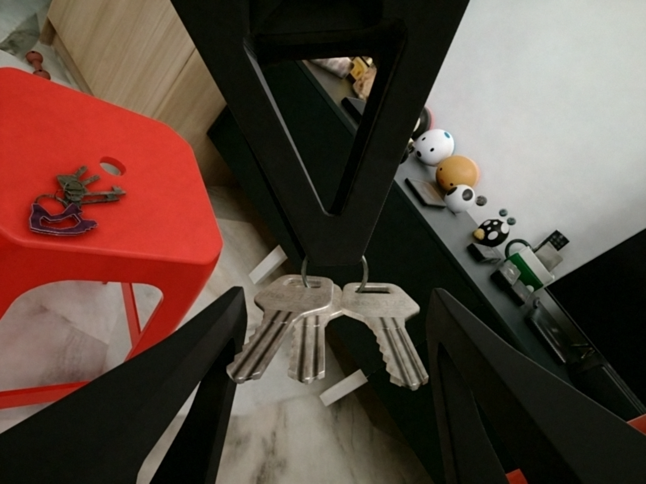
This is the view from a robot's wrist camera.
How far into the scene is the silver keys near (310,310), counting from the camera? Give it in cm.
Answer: 10.6 cm
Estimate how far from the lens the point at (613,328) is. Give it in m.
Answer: 0.922 m
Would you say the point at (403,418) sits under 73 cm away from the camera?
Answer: No
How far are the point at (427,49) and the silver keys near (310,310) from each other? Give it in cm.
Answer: 6.8 cm
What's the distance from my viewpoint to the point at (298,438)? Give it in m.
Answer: 1.010 m
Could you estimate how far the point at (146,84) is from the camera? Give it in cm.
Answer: 102.0 cm
